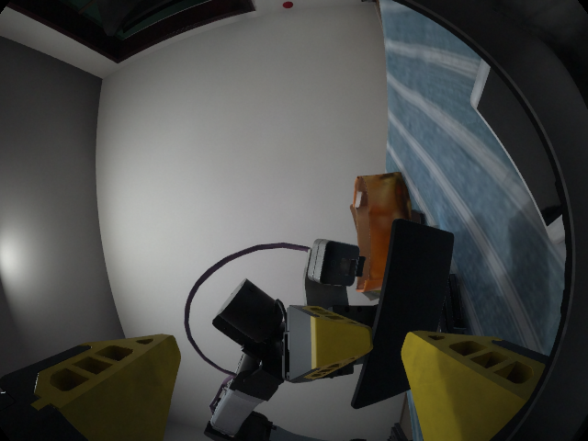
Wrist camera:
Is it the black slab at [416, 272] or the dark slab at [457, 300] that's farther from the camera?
The dark slab

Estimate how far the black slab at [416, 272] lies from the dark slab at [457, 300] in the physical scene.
16.6 cm

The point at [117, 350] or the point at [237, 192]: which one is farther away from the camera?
The point at [237, 192]

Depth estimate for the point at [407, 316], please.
14.3 cm

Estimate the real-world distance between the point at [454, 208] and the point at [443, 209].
3.1 cm

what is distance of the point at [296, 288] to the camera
168.1 cm

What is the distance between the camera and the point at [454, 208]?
26.0 cm

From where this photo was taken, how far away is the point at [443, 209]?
29.1 cm

